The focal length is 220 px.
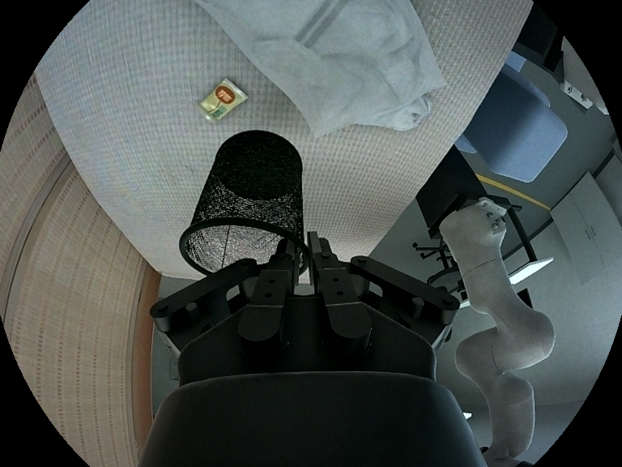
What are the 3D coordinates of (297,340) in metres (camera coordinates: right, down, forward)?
(-0.004, 0.033, 0.063)

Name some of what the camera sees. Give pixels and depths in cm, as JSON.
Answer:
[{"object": "black mesh pen holder", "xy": [246, 173], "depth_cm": 13.3}, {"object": "yellow candy packet", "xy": [218, 108], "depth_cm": 23.2}]

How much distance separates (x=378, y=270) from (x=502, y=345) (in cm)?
42.9

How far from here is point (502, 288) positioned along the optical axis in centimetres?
32.3

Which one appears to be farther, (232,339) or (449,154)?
(449,154)

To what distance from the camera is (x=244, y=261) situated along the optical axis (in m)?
0.11

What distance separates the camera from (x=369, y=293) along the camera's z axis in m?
0.12

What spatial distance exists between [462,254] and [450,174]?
0.20 m

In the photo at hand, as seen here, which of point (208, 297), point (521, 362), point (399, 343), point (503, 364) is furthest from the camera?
point (503, 364)

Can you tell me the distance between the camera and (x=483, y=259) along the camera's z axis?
371 millimetres

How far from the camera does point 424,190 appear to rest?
546 millimetres

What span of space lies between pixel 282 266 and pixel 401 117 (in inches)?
10.13

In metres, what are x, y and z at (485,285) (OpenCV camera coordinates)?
(0.361, 0.108, 0.349)

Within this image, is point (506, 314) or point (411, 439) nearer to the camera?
point (411, 439)

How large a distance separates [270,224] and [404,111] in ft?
0.78

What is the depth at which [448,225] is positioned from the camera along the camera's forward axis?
0.46 metres

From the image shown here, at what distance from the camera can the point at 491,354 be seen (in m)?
0.29

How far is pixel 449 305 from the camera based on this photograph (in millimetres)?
72
